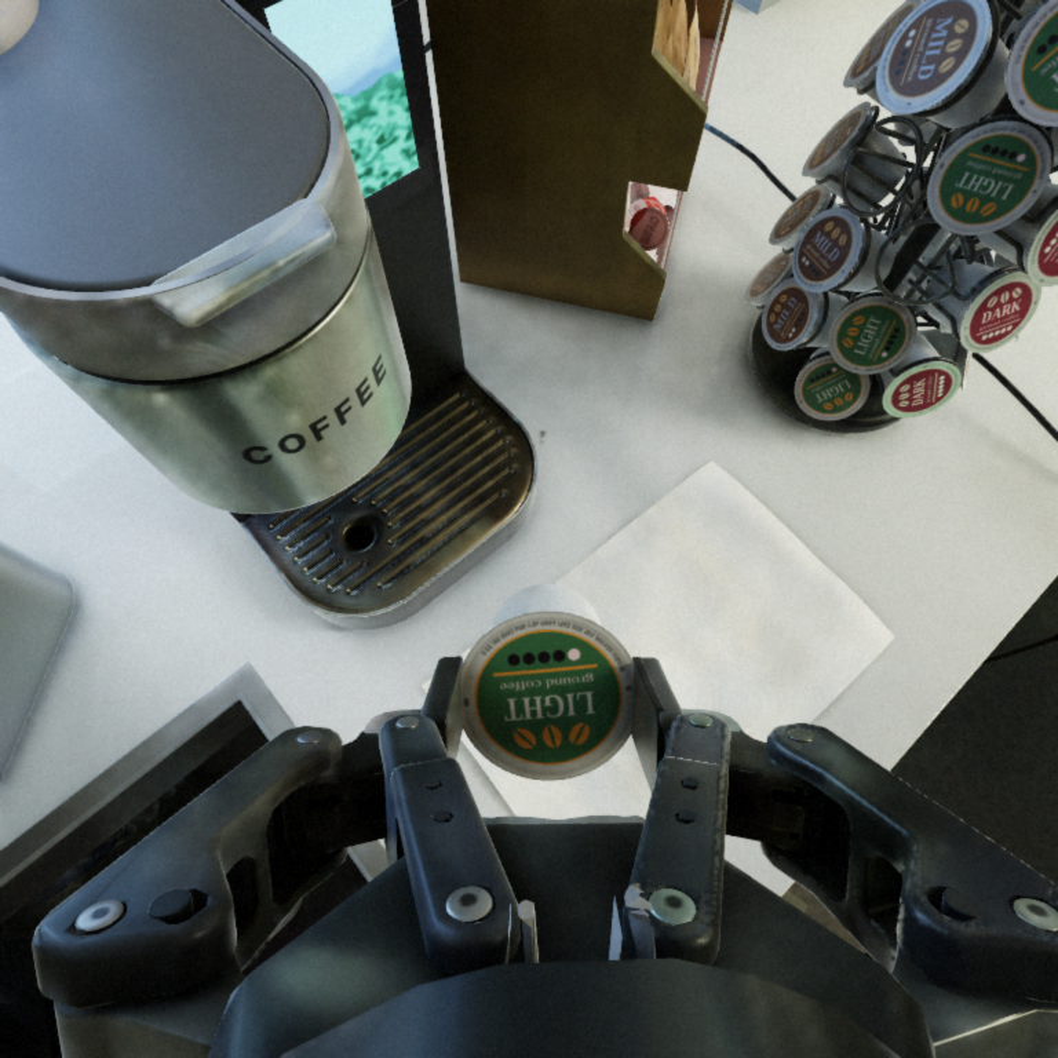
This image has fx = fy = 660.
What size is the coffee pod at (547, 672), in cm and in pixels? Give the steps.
Real size: about 5.9 cm
Edges: (547, 584), (547, 781)
Apparent size = 781 - 584 = 197 px
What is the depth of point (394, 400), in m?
0.278
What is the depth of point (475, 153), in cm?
47.1
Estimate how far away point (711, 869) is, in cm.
8.8
